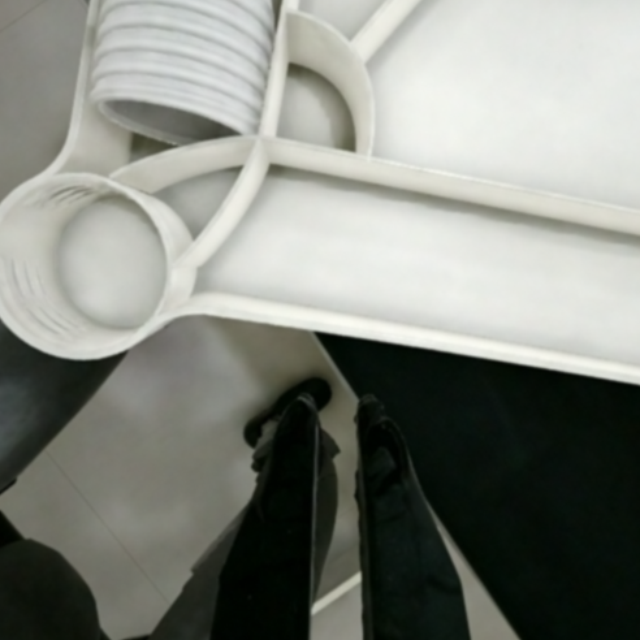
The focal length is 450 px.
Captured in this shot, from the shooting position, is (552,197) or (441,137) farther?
(441,137)

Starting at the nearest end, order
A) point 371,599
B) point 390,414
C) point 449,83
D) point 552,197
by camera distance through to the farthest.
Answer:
1. point 371,599
2. point 552,197
3. point 449,83
4. point 390,414

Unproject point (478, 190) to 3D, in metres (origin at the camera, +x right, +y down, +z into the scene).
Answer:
(0.055, -0.046, 0.154)

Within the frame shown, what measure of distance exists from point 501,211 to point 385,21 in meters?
0.084

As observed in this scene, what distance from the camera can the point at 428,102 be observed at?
0.564 ft

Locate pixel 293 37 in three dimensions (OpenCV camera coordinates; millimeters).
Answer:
(-9, -97, 147)

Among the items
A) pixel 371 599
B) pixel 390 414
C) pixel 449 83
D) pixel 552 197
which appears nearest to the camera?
pixel 371 599

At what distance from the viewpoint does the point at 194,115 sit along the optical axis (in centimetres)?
16.6

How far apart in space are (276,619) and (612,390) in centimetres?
18.3

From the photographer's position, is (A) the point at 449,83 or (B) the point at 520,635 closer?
(A) the point at 449,83

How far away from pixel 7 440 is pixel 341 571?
0.881 m

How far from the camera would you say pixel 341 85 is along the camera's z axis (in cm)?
16.3

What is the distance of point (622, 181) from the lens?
179 mm

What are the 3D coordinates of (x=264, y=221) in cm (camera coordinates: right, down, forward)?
(-2.2, -4.0, 17.7)

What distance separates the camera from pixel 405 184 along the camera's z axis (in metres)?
0.166

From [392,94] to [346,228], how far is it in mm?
55

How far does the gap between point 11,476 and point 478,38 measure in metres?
0.342

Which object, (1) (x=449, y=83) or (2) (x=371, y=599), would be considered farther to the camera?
(1) (x=449, y=83)

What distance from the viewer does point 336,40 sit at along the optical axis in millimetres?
137

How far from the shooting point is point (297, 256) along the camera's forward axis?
0.589 feet

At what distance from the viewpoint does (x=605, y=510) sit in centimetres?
20.7

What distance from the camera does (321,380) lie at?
0.941 metres

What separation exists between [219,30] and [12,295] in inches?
4.18
